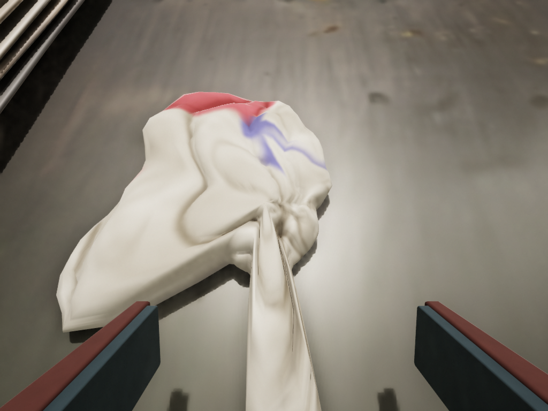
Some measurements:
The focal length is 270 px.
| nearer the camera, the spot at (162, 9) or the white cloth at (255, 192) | the white cloth at (255, 192) |
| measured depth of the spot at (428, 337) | 8 cm |
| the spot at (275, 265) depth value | 12 cm |
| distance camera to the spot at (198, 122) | 17 cm |
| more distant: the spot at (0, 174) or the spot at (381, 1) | the spot at (381, 1) |
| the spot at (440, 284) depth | 14 cm |
